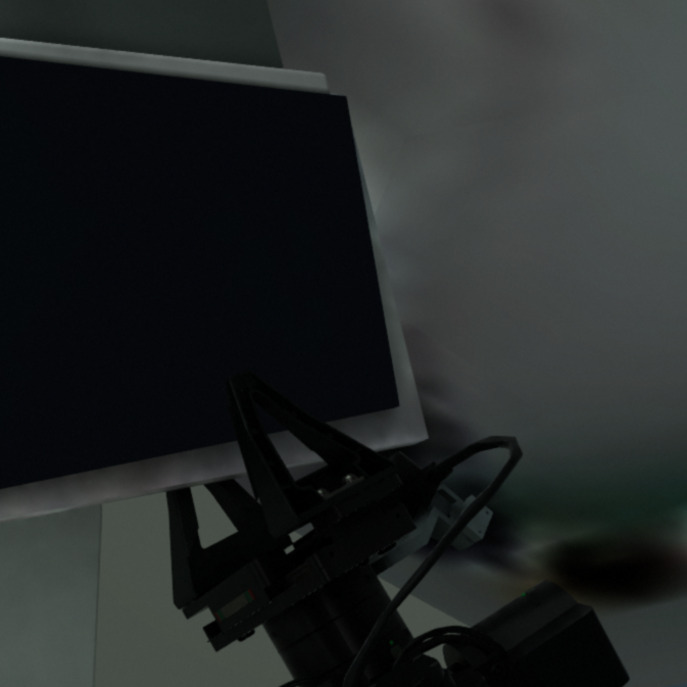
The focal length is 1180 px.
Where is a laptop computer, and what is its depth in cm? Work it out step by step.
Location: (158, 203)
Edges: (76, 46), (161, 491)
Apparent size = √((161 - 76)² + (491 - 46)²) = 453 px
Physical size ≈ 22.0 cm
Depth = focal length · physical size / apparent size = 1180 · 22.0 / 453 = 57.3 cm
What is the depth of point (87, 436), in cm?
52.4
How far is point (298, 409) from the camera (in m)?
0.545
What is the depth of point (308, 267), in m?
0.639
